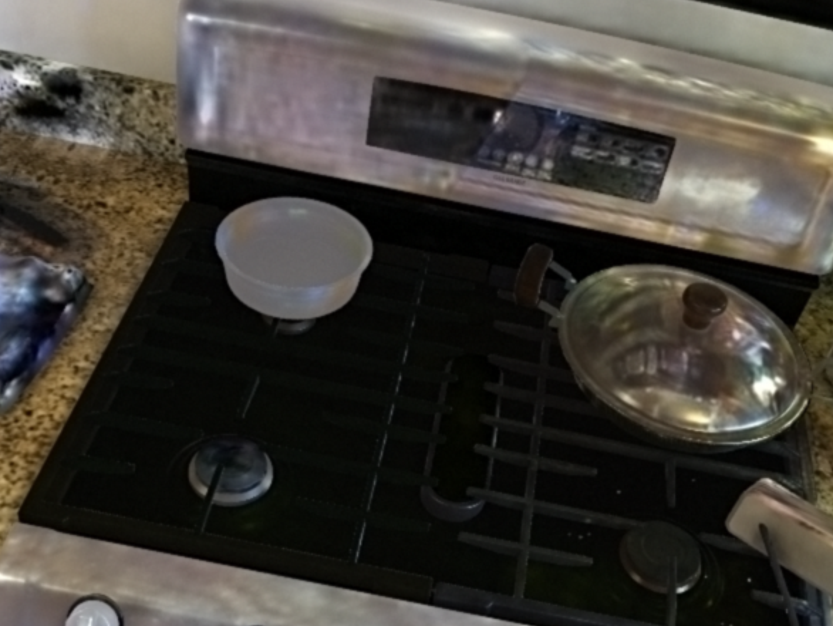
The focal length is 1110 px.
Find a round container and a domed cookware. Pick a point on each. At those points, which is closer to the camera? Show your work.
Round container: at (255, 243), depth ≈ 127.8 cm
Domed cookware: at (745, 391), depth ≈ 110.2 cm
Comparison: 110.2 < 127.8
Closer: domed cookware
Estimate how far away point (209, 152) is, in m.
1.293
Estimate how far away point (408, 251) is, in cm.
133.6
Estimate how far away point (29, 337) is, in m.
1.138
